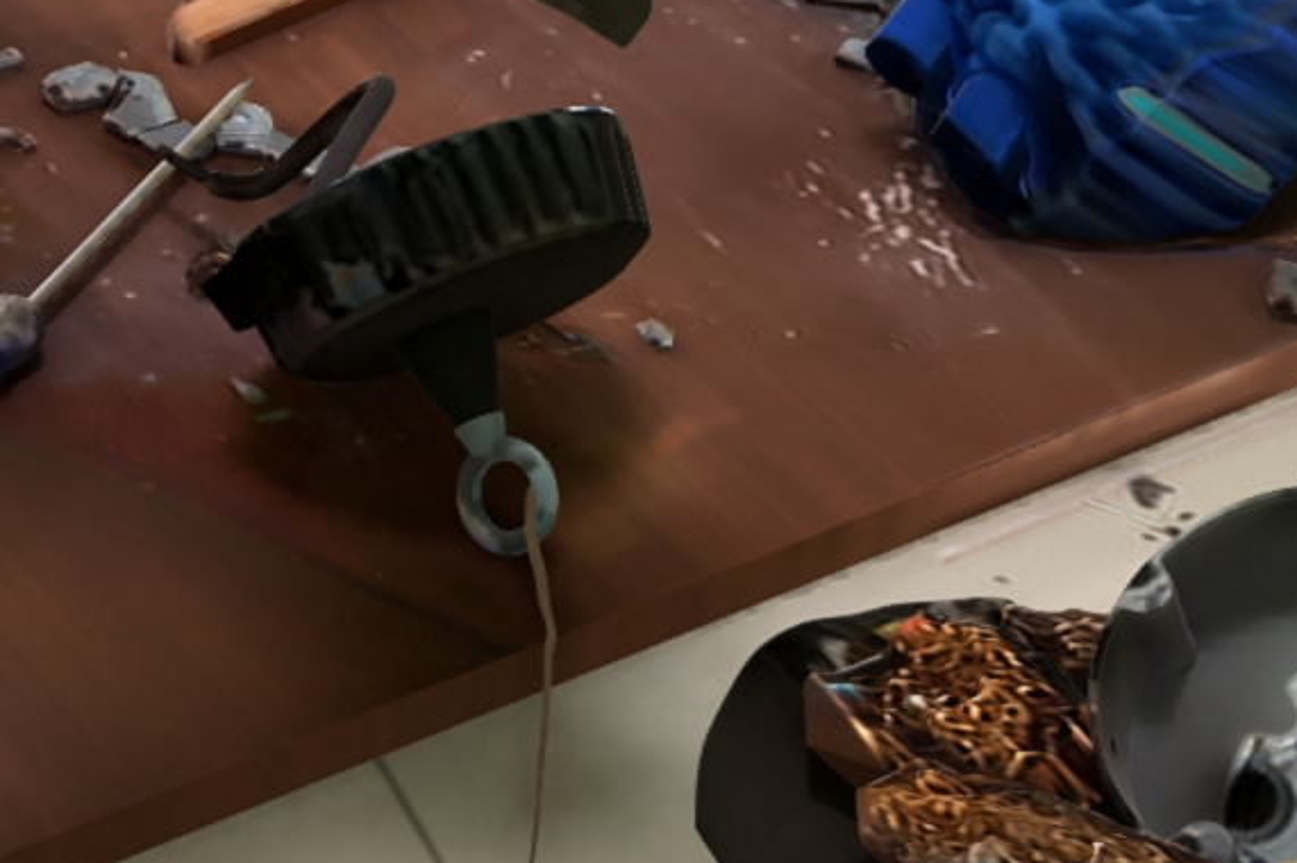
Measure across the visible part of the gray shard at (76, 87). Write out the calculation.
Physical size ~ 2.6 cm
Opposite edges: (43, 97), (118, 76)
Size in pixels = sqrt((118 - 43)**2 + (97 - 76)**2) = 78 px
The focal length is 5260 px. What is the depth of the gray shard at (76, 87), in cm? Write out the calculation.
Distance from the camera = focal length * physical size / size in pixels = 5260 * 2.6 / 78 = 175.3 cm
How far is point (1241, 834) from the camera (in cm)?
144.4
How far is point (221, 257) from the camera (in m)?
1.657
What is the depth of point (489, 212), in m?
1.522
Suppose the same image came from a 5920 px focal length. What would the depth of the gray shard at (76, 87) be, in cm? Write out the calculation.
Distance from the camera = focal length * physical size / size in pixels = 5920 * 2.6 / 78 = 197.3 cm
